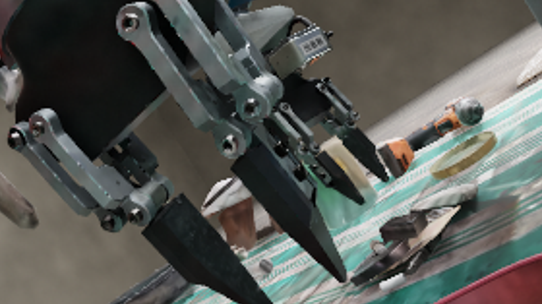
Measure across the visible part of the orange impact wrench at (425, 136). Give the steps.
Actual span ≈ 20.6 cm
Endpoints: (385, 162), (481, 102)
Apparent span = √((481 - 385)² + (162 - 102)²) = 113 px
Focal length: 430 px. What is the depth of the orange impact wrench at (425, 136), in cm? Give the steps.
Depth = focal length × actual span / apparent span = 430 × 20.6 / 113 = 78.4 cm
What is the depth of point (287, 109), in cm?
38.6
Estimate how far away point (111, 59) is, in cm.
11.8
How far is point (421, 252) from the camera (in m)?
0.357
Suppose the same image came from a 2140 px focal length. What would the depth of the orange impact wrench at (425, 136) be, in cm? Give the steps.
Depth = focal length × actual span / apparent span = 2140 × 20.6 / 113 = 390.1 cm
